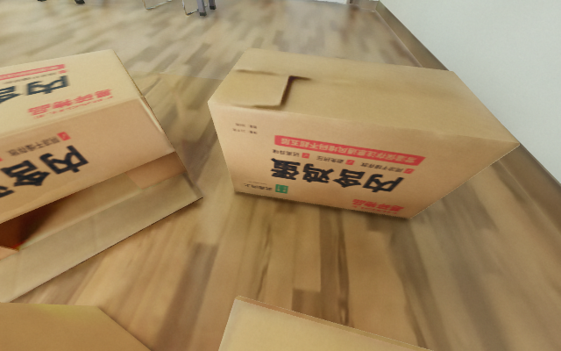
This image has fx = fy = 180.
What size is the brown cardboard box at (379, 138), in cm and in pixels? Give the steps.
Real size: about 61.0 cm
Opposite edges: (212, 119), (506, 153)
Size in pixels = sqrt((506 - 212)^2 + (153 - 119)^2) = 296 px
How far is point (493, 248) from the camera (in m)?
0.58
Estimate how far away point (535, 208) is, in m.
0.68
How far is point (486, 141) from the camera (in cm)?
35.1
